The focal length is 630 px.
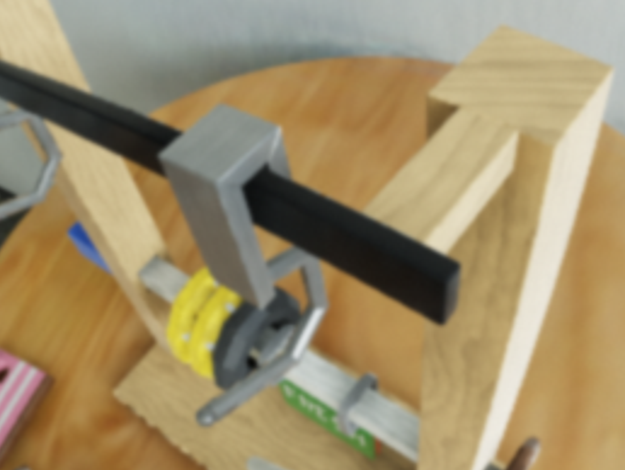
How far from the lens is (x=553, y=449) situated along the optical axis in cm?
32.5

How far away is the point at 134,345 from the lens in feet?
1.341

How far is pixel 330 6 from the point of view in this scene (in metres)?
0.602

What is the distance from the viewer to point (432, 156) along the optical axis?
8.7cm

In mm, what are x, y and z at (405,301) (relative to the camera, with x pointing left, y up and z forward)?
(-12, -8, 80)

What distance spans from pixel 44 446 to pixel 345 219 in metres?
0.366

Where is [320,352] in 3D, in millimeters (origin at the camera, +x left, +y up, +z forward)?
(-5, -70, 372)

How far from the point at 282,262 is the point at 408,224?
3.7 cm

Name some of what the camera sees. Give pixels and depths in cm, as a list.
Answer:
- yellow spotted ring (204, 342): 27.6 cm
- pole (374, 410): 25.2 cm
- hook (228, 253): 9.5 cm
- pink striped slab (10, 408): 38.0 cm

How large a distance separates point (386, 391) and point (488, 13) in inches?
13.36

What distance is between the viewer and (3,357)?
40.8 cm

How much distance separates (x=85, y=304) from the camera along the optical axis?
43.8cm

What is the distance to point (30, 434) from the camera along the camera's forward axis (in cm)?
37.6

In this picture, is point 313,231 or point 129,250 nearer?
point 313,231

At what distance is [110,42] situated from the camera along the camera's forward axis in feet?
2.805

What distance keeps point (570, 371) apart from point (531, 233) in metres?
0.291
